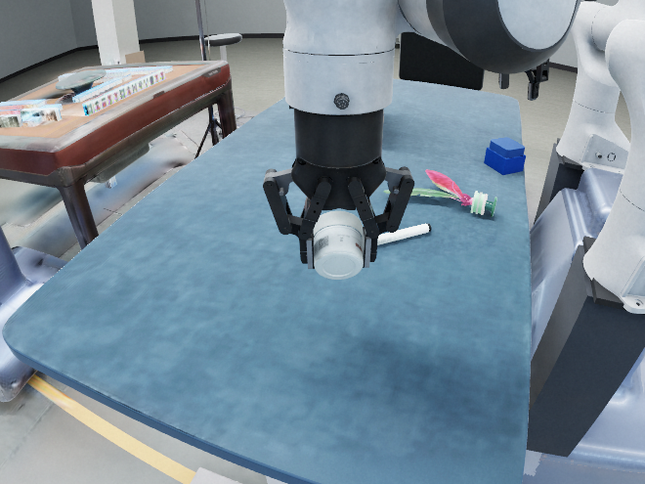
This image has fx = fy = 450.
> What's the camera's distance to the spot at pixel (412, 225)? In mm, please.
About 736mm
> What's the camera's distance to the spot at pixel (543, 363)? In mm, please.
About 752mm
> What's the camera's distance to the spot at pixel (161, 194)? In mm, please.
About 846mm
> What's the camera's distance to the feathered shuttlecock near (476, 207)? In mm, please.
About 749mm
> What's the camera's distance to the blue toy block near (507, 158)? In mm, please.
About 874mm
